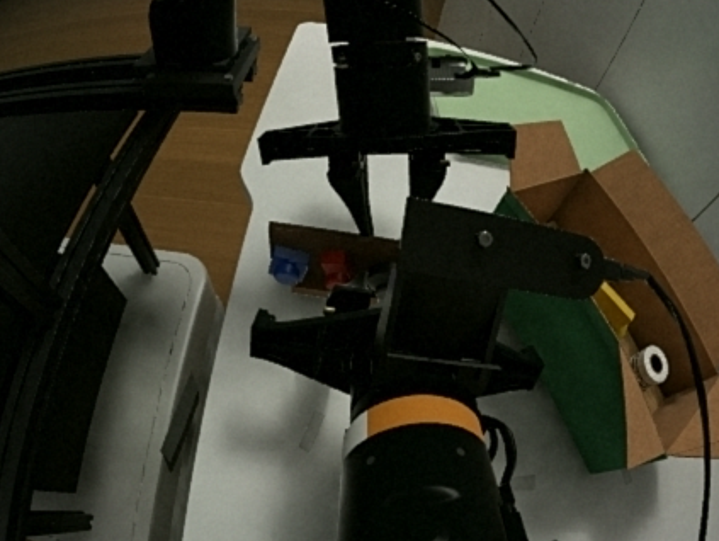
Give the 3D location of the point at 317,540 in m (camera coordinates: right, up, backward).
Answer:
(-0.026, -0.183, -0.222)

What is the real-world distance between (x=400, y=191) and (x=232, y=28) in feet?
0.847

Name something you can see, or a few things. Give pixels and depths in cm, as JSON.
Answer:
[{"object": "blue block", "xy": [284, 262], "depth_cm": 27.6}]

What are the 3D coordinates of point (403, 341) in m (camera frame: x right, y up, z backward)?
(0.017, -0.027, -0.149)

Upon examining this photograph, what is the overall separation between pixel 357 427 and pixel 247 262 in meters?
0.223

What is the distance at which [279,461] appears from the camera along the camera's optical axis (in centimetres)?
24.7

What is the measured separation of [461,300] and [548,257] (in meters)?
0.039

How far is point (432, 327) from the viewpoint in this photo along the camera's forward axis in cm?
14.6

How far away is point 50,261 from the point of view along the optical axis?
27.6 cm

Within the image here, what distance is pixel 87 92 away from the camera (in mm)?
370

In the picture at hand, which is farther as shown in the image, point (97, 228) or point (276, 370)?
point (97, 228)

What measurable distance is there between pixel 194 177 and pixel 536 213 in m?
1.284

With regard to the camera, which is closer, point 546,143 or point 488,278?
point 488,278

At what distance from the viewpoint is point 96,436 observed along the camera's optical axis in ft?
1.796

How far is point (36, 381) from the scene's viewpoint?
22.7 cm

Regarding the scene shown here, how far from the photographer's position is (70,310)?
272mm

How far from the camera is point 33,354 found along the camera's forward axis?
0.789 feet

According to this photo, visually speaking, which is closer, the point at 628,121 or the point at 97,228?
the point at 97,228
